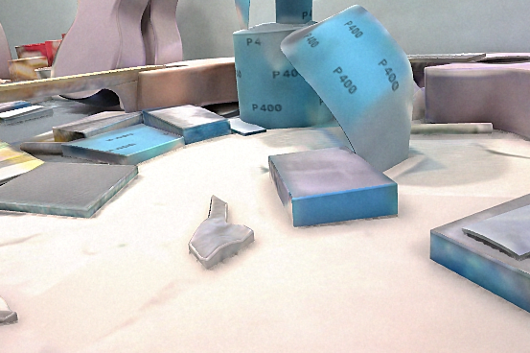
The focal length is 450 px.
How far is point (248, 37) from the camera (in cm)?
57.8
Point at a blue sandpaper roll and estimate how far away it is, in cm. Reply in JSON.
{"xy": [356, 47], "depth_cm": 46.4}
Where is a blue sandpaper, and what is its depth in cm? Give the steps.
Location: (138, 149)
Edge pixels: (81, 158), (176, 134)
Size in pixels = sqrt((176 - 81)^2 + (158 - 134)^2) = 98 px
Actual size ≈ 11.7 cm
Depth = focal length * actual size / size in pixels = 450 * 11.7 / 98 = 53.7 cm
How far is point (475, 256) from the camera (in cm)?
23.5
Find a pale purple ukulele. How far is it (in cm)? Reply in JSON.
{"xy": [101, 22], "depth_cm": 83.2}
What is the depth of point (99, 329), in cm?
23.3
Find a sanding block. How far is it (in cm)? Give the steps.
Location: (345, 181)
Edge pixels: (276, 192), (389, 177)
Size in pixels = sqrt((389 - 276)^2 + (192 - 177)^2) = 114 px
Actual size ≈ 8.8 cm
Depth = focal length * actual size / size in pixels = 450 * 8.8 / 114 = 34.7 cm
